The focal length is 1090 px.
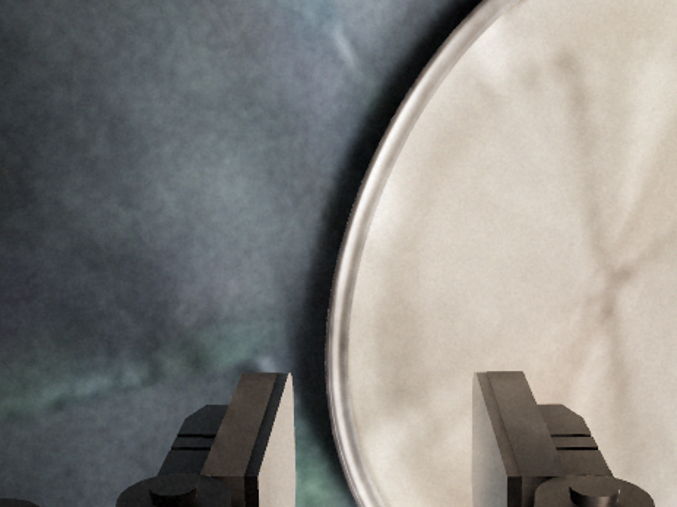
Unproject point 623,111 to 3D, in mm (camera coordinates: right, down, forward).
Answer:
(56, -28, 214)

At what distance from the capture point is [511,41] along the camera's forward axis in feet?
0.638

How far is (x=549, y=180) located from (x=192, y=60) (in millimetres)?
75

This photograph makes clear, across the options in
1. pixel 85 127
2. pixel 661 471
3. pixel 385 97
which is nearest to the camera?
pixel 85 127

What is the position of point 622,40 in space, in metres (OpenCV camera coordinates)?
(0.054, -0.041, 0.209)

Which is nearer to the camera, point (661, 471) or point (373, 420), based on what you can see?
point (373, 420)

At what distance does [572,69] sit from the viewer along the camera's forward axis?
0.673 feet

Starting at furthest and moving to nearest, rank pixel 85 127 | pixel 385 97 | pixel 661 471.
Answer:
pixel 661 471 → pixel 385 97 → pixel 85 127

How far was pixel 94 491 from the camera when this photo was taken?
17.9cm

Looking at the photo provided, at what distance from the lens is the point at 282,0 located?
0.177 metres

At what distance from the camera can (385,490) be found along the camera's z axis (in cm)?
19.8

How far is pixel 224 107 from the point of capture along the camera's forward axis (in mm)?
176

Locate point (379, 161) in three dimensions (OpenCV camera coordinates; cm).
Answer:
(0.7, -1.5, 17.5)

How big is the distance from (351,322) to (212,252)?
2.7cm

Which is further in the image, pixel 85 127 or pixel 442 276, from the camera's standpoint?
pixel 442 276

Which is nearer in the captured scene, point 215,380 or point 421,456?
point 215,380

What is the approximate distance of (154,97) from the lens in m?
0.170

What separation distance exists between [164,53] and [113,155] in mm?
18

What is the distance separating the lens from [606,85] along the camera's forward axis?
0.689 feet

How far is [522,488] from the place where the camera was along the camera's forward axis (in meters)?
0.121

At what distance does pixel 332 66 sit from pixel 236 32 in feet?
0.060

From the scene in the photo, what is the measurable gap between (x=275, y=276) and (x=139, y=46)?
1.79 inches
